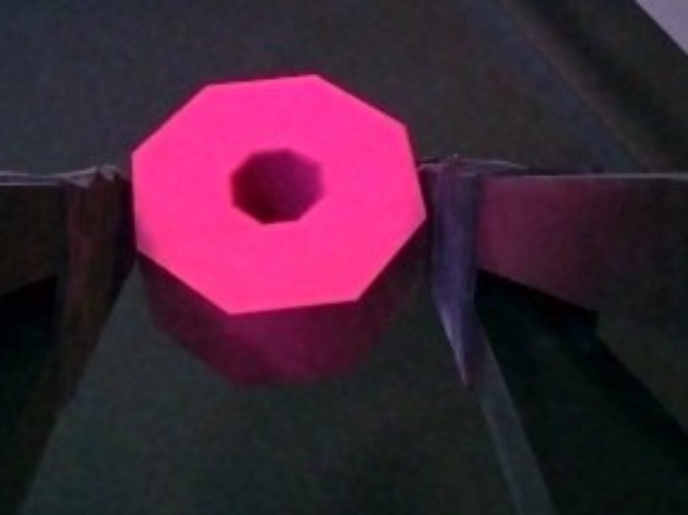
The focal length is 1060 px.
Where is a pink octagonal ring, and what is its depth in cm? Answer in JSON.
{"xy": [289, 239], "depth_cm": 12.2}
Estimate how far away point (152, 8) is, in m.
0.230
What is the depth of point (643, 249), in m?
0.069
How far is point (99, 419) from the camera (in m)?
0.173
